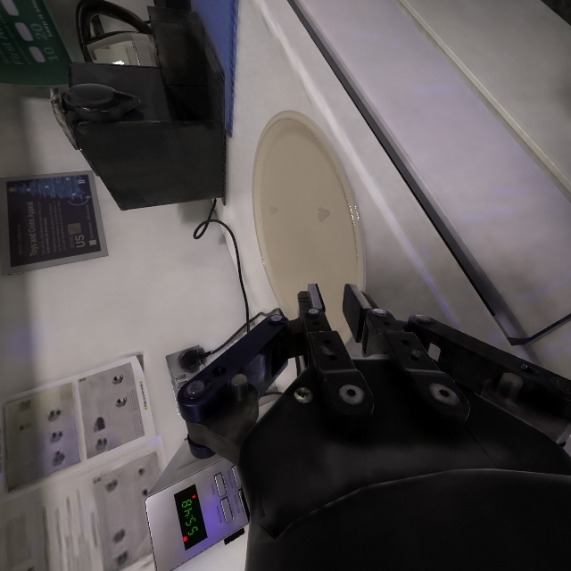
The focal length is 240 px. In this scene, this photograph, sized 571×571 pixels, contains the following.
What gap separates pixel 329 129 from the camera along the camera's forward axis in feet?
0.661

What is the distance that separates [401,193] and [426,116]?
0.405 ft

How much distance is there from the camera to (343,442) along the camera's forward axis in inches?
2.49

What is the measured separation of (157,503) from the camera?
0.924ft

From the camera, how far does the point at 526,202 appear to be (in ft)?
0.724

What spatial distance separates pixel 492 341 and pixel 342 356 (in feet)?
0.412

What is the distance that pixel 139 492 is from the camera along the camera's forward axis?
1.676 feet

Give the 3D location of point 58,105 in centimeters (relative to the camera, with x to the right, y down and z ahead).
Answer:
(-33.6, -26.6, 36.1)

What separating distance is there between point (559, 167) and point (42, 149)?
1.202m

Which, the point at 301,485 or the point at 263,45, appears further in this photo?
the point at 263,45

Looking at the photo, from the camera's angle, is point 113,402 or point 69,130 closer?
point 69,130

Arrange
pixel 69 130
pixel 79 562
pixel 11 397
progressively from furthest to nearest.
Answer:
1. pixel 11 397
2. pixel 79 562
3. pixel 69 130

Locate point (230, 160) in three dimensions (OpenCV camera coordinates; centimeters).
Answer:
(-11.3, -25.9, 50.3)

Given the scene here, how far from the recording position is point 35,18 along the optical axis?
0.644m

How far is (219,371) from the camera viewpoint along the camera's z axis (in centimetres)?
8.8

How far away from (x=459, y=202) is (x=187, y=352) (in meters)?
0.612

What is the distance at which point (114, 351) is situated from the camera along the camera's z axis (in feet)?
1.962
